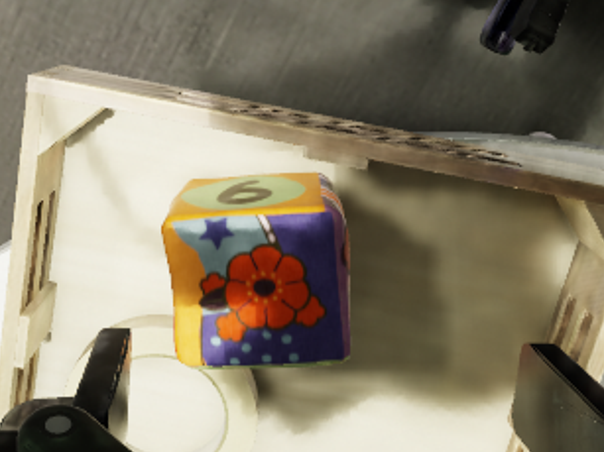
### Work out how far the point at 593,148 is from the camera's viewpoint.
Roughly 39.2 centimeters.

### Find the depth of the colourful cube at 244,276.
Roughly 31.4 centimeters.

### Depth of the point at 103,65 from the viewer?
Roughly 106.8 centimeters.

